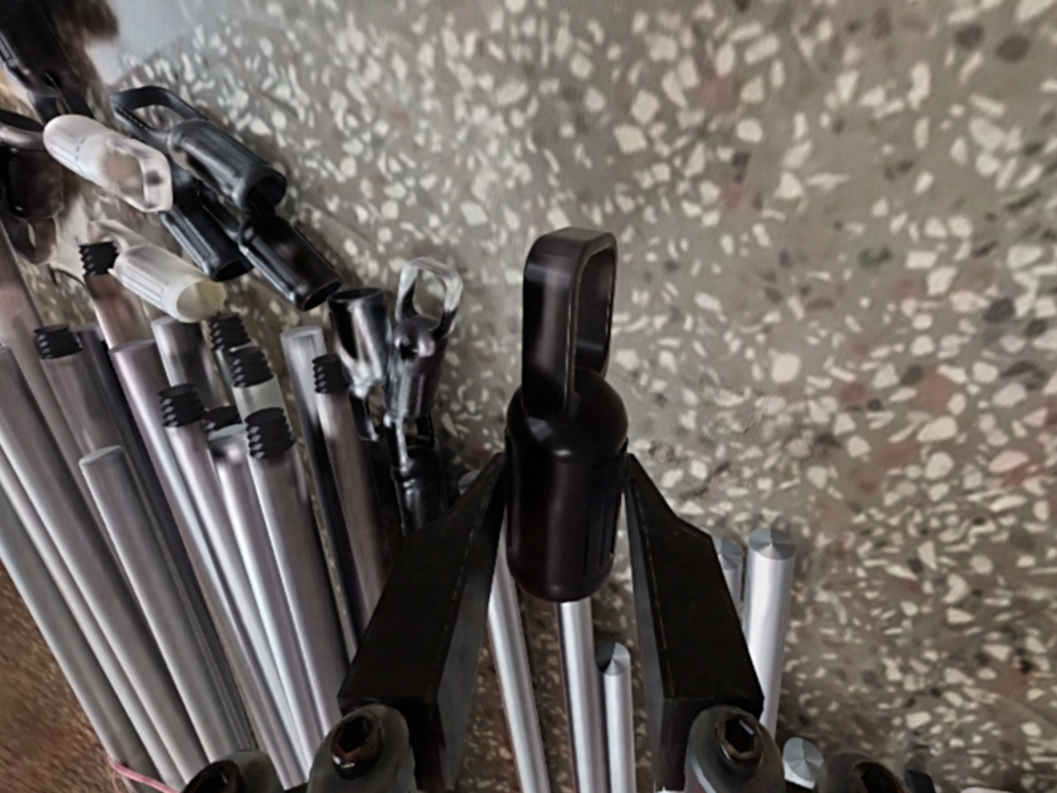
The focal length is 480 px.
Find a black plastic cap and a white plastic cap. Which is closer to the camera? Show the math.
Black plastic cap: at (570, 446), depth: about 9.4 cm
White plastic cap: at (116, 157), depth: about 22.8 cm
Depths: 9.4 < 22.8
Answer: black plastic cap
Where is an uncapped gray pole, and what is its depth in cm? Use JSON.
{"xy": [621, 772], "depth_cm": 29.7}
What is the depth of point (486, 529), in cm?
8.9
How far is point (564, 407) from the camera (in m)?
0.09
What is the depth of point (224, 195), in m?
0.23
